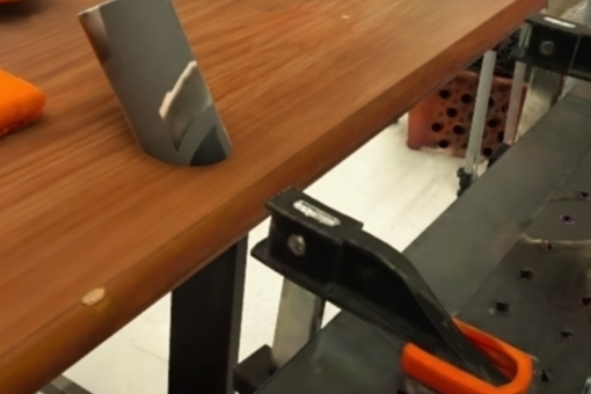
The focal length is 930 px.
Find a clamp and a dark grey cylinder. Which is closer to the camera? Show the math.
Clamp: pixel (348, 265), depth ≈ 32.4 cm
Dark grey cylinder: pixel (129, 53), depth ≈ 41.5 cm
Compare the depths: 32.4 < 41.5
Closer: clamp
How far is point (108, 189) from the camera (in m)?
0.407
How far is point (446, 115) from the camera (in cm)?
197.0
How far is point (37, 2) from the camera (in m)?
0.586
